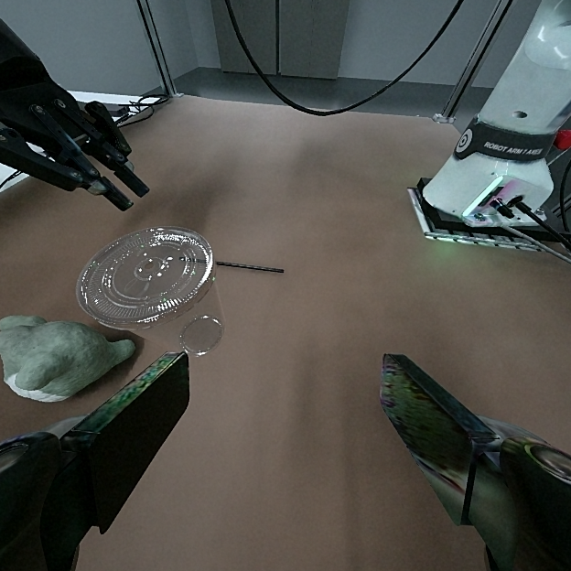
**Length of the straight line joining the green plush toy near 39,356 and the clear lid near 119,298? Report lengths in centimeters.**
12.1 cm

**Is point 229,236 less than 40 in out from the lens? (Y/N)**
Y

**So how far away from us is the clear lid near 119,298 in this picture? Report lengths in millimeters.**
149 mm

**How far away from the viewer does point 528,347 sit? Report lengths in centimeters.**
28.6 cm

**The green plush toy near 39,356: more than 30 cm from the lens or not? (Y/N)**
N

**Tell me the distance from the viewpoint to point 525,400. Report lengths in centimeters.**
24.7 cm

